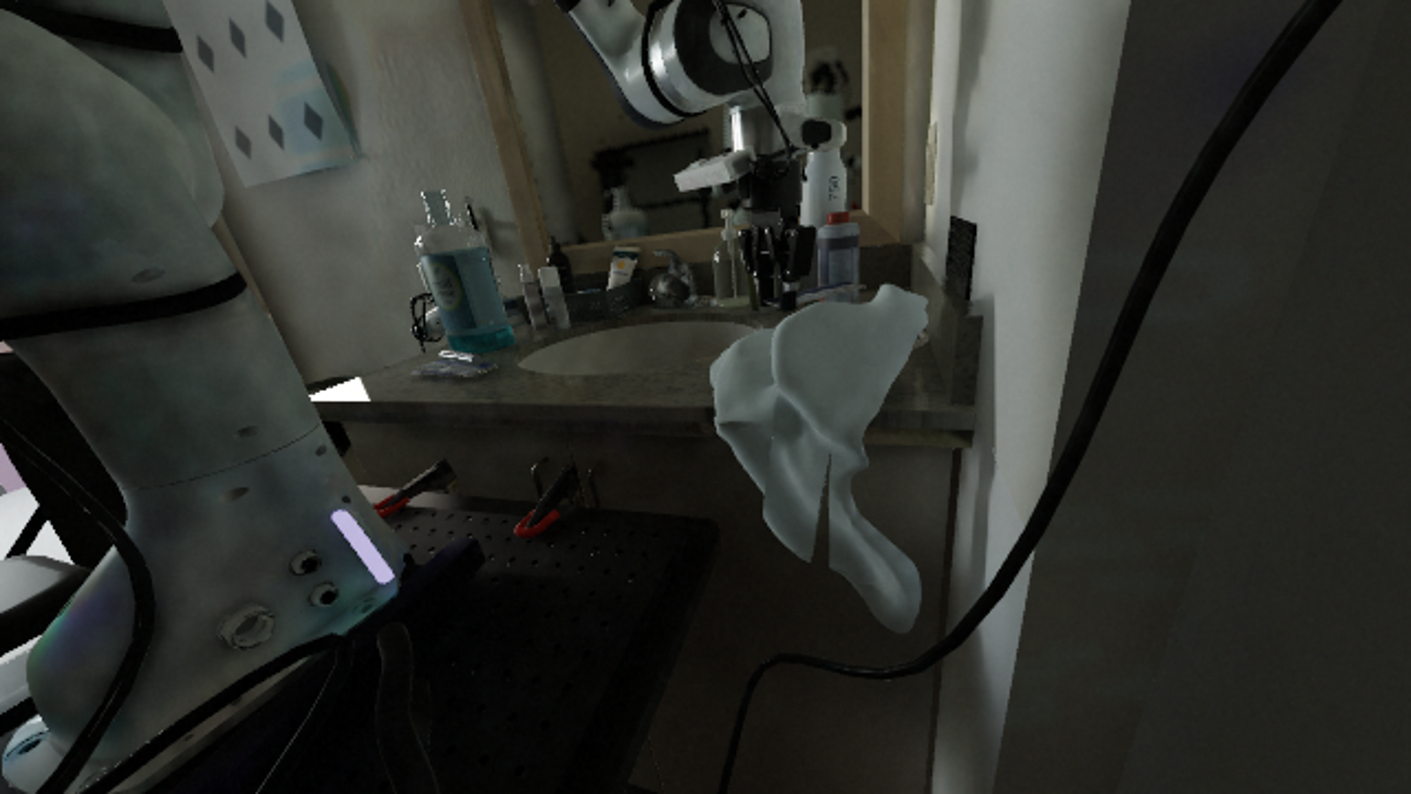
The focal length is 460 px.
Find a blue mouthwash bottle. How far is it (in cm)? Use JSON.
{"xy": [455, 294], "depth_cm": 77.7}
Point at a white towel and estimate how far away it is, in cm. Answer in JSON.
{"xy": [832, 398], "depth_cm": 35.3}
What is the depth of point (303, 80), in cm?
110.3
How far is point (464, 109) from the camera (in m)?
1.027
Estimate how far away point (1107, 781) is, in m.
0.283
